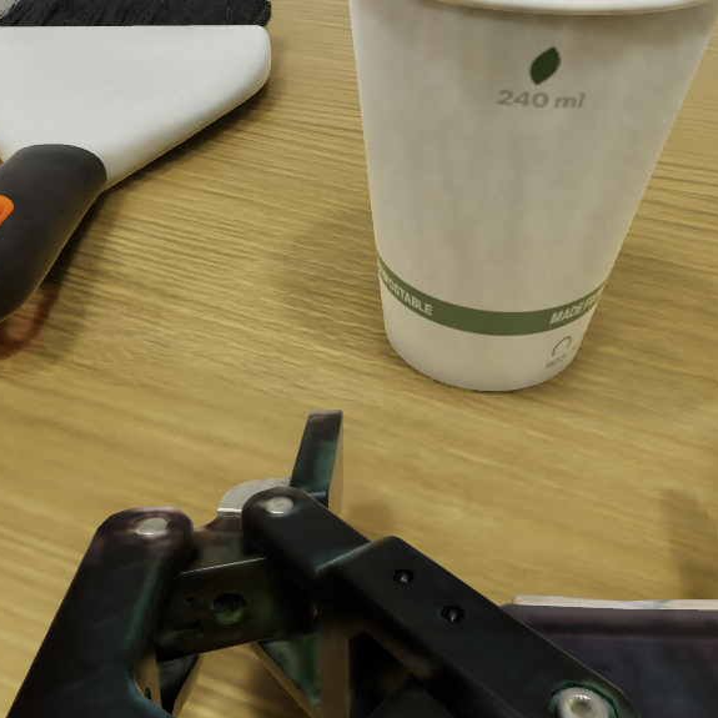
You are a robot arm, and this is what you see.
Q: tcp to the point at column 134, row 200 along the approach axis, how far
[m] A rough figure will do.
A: 0.13
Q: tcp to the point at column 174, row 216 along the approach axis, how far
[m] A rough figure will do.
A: 0.12
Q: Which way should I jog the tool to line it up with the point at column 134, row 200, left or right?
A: left
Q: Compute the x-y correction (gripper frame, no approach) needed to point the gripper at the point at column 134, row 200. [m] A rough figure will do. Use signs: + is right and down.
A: (-0.13, -0.04)
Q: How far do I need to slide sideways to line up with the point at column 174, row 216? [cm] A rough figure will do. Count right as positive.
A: -12
